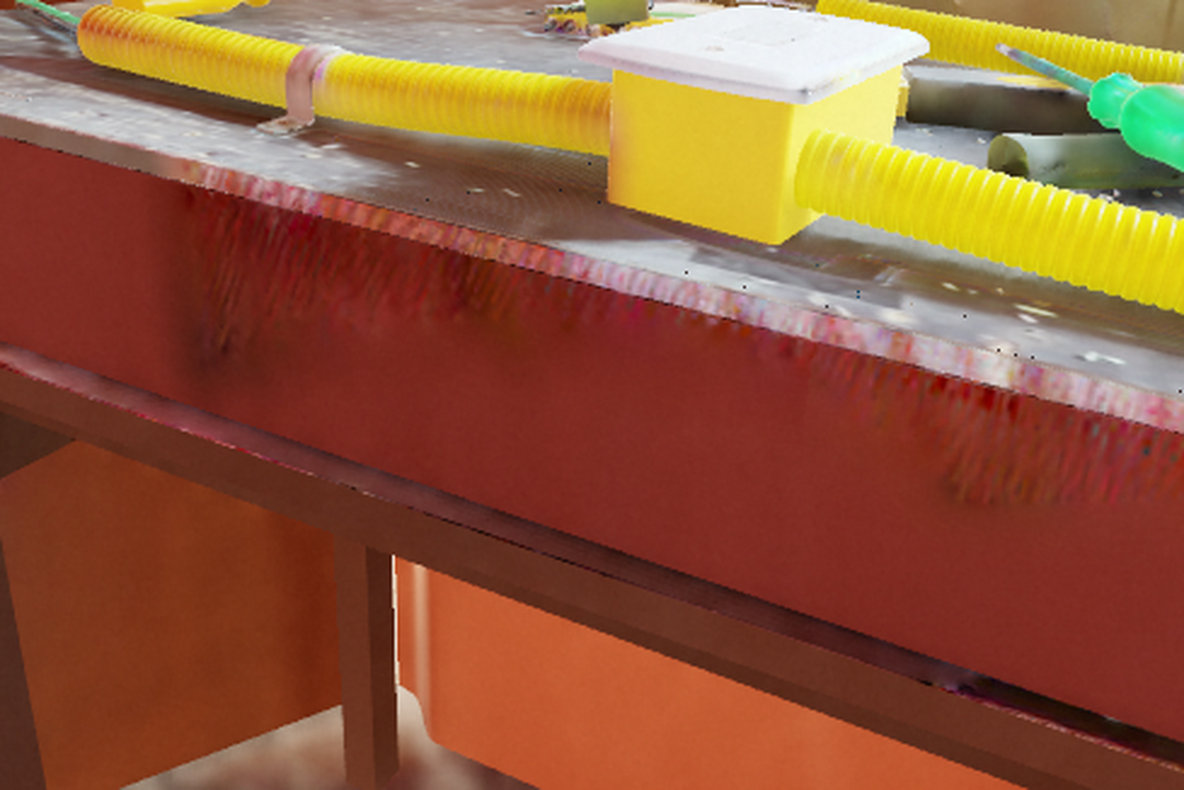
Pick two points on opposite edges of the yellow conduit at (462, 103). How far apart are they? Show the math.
Actual size ≈ 2.3 cm
Endpoints: (459, 135), (467, 67)
Size in the image = √((467 - 459)² + (135 - 67)²) = 68 px
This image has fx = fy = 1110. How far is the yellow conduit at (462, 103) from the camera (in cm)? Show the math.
Depth = focal length · actual size / size in the image = 1110 · 2.3 / 68 = 37.5 cm
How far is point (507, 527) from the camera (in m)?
0.341
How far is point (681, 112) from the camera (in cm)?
32.9
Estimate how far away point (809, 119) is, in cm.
32.6
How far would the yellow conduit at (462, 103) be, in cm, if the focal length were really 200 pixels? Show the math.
Depth = focal length · actual size / size in the image = 200 · 2.3 / 68 = 6.8 cm
